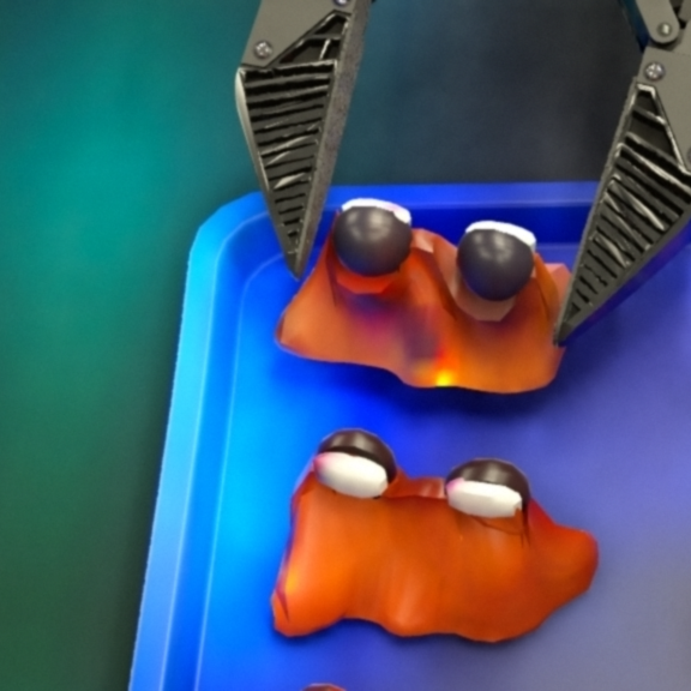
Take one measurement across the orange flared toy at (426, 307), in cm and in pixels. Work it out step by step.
True span ≈ 4.0 cm
Opposite edges: (412, 386), (439, 235)
Apparent span = √((439 − 412)² + (386 − 235)²) = 153 px
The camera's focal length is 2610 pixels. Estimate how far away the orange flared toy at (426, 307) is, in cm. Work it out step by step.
Distance = focal length × true span ÷ apparent span = 2610 × 4.0 ÷ 153 = 68.2 cm
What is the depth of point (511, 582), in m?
0.62
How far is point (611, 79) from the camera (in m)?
0.77
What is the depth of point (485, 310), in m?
0.66
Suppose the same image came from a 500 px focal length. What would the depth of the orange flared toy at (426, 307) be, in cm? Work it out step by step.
Distance = focal length × true span ÷ apparent span = 500 × 4.0 ÷ 153 = 13.1 cm
